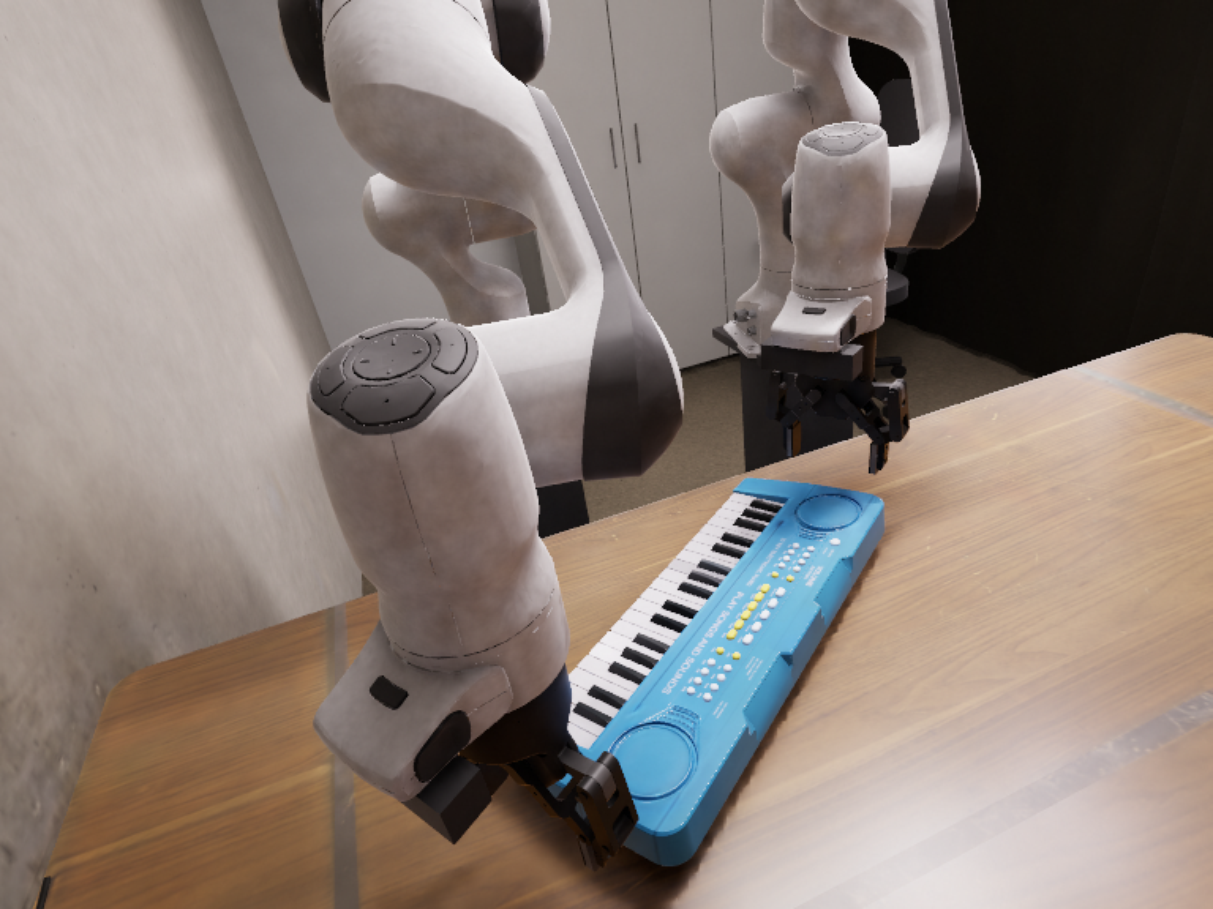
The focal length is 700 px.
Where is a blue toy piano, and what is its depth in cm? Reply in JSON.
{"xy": [793, 551], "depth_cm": 66.9}
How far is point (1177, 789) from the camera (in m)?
0.479
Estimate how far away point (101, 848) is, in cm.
55.5
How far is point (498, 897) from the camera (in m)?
0.480
